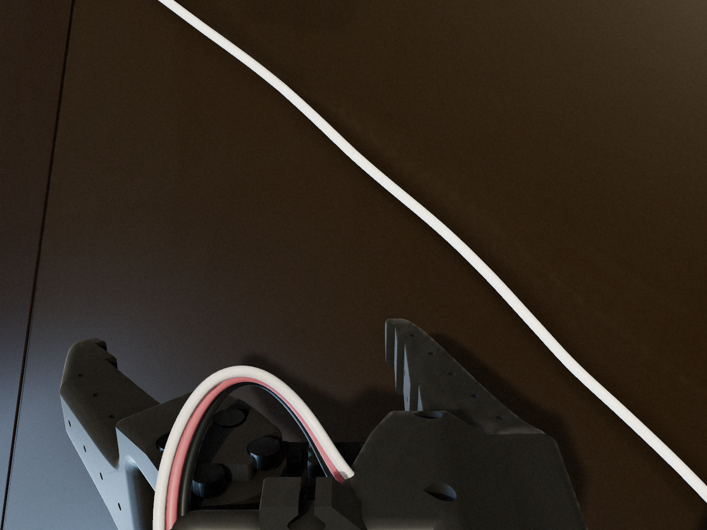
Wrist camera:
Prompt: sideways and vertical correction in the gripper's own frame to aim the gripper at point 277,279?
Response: 1.9cm left, then 2.8cm down

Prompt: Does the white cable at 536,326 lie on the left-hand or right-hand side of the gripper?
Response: right

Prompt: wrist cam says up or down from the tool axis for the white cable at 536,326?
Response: down

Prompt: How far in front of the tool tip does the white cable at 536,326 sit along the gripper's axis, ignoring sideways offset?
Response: 3.0cm

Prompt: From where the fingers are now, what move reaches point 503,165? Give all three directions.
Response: 5.3cm right, then 2.3cm up, then 5.7cm forward

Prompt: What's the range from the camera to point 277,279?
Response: 30.2cm

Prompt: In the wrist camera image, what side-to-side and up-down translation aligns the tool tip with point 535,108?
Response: 6.1cm right, then 4.1cm up

